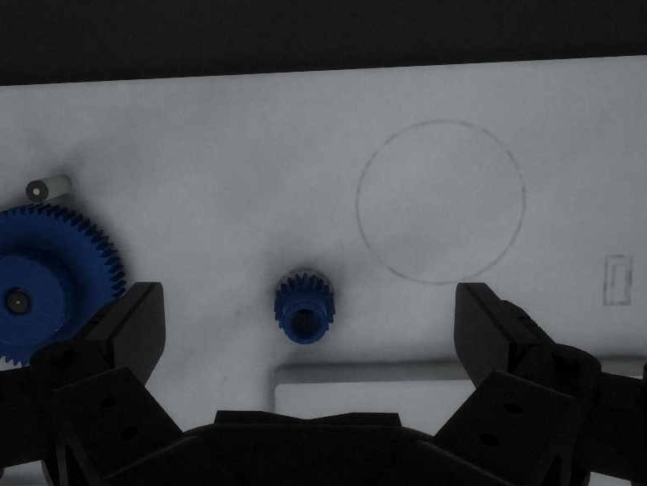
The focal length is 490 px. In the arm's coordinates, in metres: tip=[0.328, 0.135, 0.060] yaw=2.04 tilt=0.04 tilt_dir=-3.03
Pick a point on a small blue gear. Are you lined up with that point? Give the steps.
Small blue gear: at (311, 323)
Going straight down, the gripper lands at: (306, 266)
Offset right in the picture ≈ 0.002 m
Offset up in the picture ≈ -0.018 m
Picture right, in the arm's axes = (cos(yaw), sin(yaw)) = (cos(2.04), sin(2.04)) = (-0.452, 0.892)
Picture up, in the arm's axes = (-sin(yaw), cos(yaw)) = (-0.892, -0.452)
Move = offset right × picture right + offset up × picture up = 0.002 × (-0.452, 0.892) + (-0.018) × (-0.892, -0.452) = (0.015, 0.010) m
New position = tip + move = (0.328, 0.135) + (0.015, 0.010) = (0.343, 0.145) m
Distance to move = √(0.015² + 0.010²) = 0.018 m
Lined up (within 0.02 m)? 0.018 < 0.02, so yes
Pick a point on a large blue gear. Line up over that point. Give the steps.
Large blue gear: at (58, 262)
Going straight down, the gripper lands at: (306, 266)
Offset right in the picture ≈ -0.088 m
Offset up in the picture ≈ 0.005 m
Picture right, in the arm's axes = (cos(yaw), sin(yaw)) = (cos(2.04), sin(2.04)) = (-0.452, 0.892)
Picture up, in the arm's axes = (-sin(yaw), cos(yaw)) = (-0.892, -0.452)
Move = offset right × picture right + offset up × picture up = -0.088 × (-0.452, 0.892) + 0.005 × (-0.892, -0.452) = (0.035, -0.081) m
New position = tip + move = (0.328, 0.135) + (0.035, -0.081) = (0.363, 0.054) m
Distance to move = √(0.035² + (-0.081)²) = 0.088 m
Lined up before the move (within 0.02 m)? 0.088 ≥ 0.02, so no
